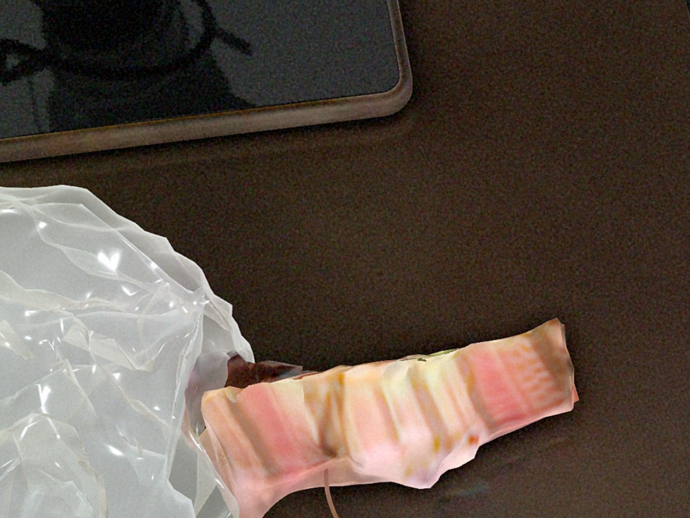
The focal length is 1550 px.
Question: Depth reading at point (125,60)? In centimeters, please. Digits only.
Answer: 57.3

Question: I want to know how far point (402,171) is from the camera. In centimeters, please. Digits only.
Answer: 55.6

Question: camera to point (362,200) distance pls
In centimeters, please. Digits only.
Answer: 55.0

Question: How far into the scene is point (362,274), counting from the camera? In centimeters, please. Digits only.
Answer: 53.4

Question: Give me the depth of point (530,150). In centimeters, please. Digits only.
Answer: 55.9

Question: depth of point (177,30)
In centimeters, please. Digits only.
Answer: 58.0

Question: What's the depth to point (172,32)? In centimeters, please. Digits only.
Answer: 57.9

